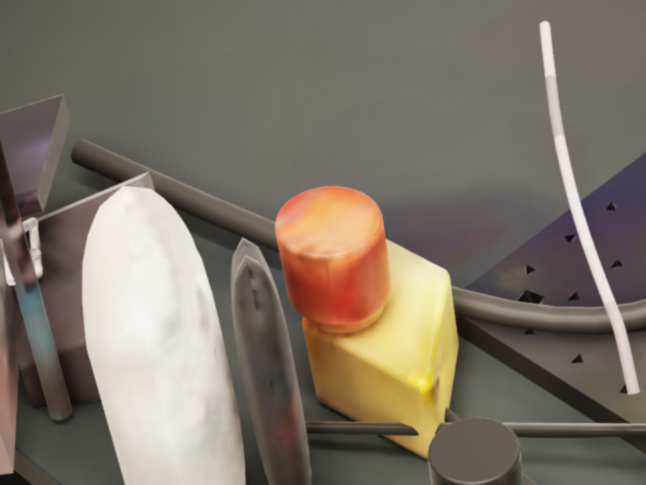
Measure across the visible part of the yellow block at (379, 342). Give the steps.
Real size ≈ 10.3 cm
Opposite edges: (349, 187), (400, 445)
Size in the image = √((400 - 349)² + (445 - 187)²) = 263 px
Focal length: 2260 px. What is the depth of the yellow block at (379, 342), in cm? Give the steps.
Distance from the camera = focal length · real size / size in the image = 2260 · 10.3 / 263 = 88.5 cm
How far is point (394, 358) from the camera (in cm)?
85.2
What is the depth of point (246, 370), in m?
0.785
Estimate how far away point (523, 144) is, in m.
1.011
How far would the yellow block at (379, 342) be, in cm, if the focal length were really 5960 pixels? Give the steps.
Distance from the camera = focal length · real size / size in the image = 5960 · 10.3 / 263 = 233.4 cm
